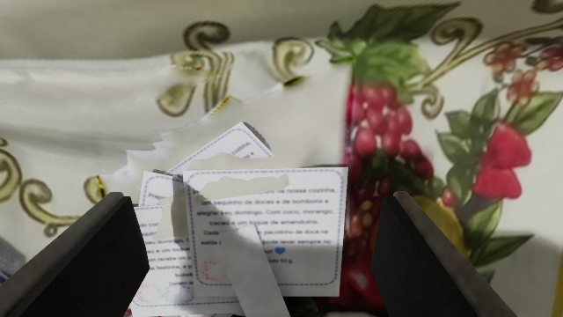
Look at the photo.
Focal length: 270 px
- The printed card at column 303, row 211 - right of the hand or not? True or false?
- true
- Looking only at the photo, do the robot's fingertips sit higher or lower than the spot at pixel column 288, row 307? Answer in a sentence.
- The robot's fingertips are higher in the photo.
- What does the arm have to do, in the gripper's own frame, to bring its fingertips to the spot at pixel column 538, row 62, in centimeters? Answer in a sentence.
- You'd move 9.9 centimeters to the right, 4.7 centimeters up and 3.6 centimeters forward.
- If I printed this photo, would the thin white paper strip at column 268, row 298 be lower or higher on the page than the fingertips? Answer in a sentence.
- The thin white paper strip at column 268, row 298 is lower in the photo.
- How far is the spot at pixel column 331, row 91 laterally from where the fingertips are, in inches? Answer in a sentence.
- The lateral shift required before the jaws line up with the spot at pixel column 331, row 91 is 1.0 inches to the right.
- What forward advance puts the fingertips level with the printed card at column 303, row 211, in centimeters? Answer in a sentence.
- In the gripper's forward direction, the gap from the tips to the printed card at column 303, row 211 measures 1.8 centimeters.
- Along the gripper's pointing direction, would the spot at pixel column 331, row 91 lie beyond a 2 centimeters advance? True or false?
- true
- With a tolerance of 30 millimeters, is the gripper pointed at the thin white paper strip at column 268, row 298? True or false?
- false
